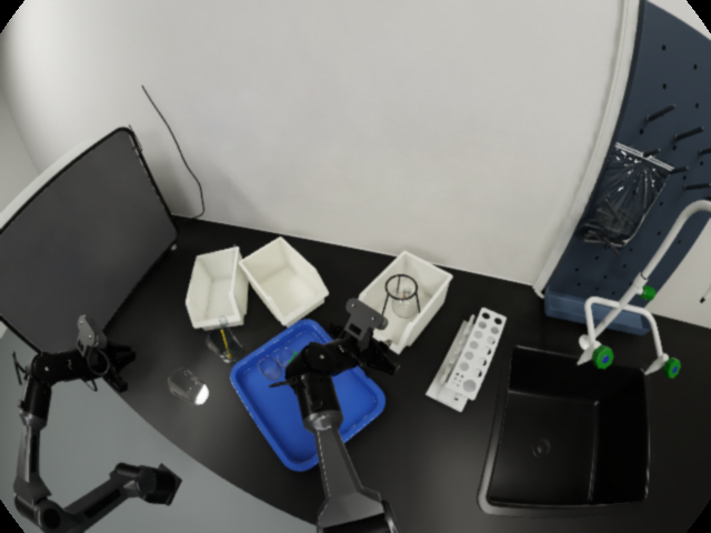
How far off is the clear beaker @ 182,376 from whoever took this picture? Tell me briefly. It's about 64.2 cm away.
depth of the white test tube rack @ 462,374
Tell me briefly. Looks like 57.7 cm.
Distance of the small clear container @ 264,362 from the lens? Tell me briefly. Approximately 69.7 cm.
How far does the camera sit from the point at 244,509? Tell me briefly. Close to 97.0 cm.
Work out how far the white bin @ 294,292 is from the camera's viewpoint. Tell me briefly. Approximately 88.3 cm.
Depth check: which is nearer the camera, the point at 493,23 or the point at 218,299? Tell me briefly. It's the point at 493,23.
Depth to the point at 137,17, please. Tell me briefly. It's roughly 52.3 cm from the lens.
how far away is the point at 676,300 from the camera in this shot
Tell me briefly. 58.4 cm.
